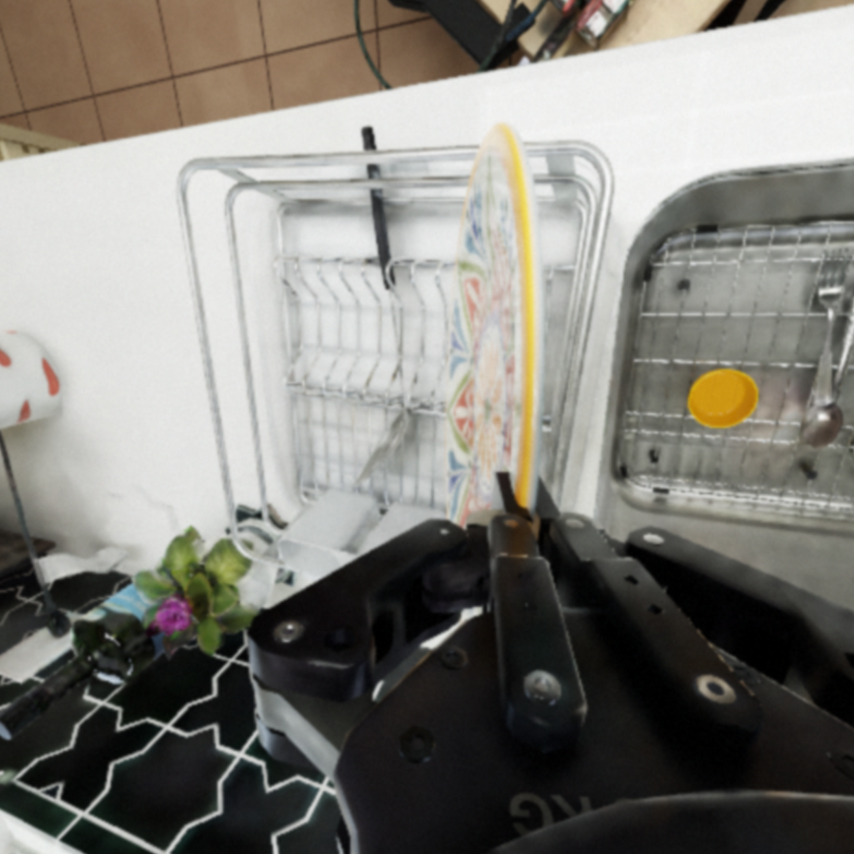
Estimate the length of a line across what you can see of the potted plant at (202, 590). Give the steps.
Physical size ≈ 12.6 cm
Edges: (166, 551), (238, 630)
Size in the image = √((238 - 166)² + (630 - 551)²) = 107 px
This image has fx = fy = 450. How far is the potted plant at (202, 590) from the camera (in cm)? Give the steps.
Distance from the camera = focal length · physical size / size in the image = 450 · 12.6 / 107 = 53.0 cm
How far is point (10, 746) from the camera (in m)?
0.52
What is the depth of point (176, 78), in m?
1.39
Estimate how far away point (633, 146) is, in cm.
36.4
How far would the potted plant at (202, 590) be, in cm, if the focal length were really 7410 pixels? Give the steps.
Distance from the camera = focal length · physical size / size in the image = 7410 · 12.6 / 107 = 872.6 cm
